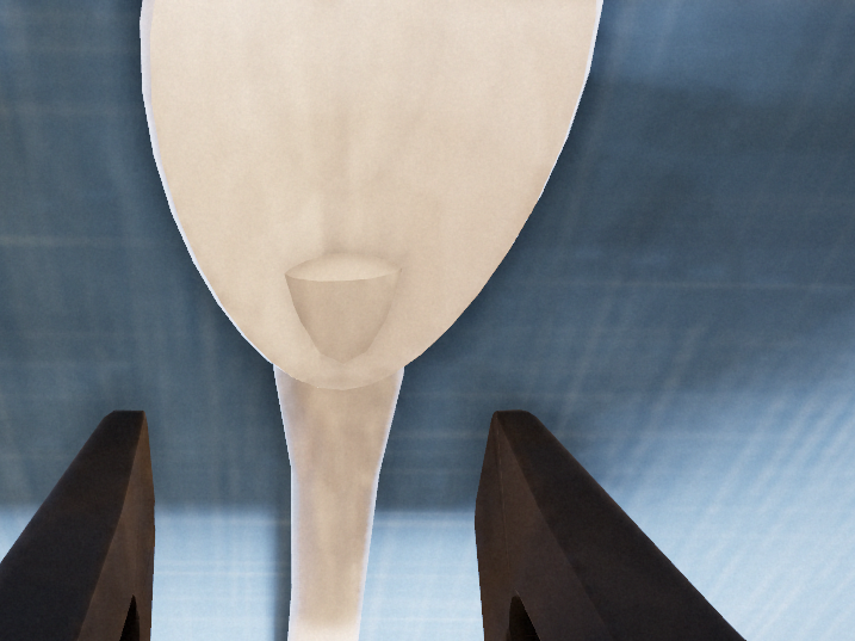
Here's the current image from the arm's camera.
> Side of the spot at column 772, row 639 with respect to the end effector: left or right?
Right
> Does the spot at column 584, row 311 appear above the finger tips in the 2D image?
Yes
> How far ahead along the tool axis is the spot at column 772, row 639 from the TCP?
0.8 inches
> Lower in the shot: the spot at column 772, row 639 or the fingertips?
The spot at column 772, row 639
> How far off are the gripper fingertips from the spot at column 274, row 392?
0.5 inches
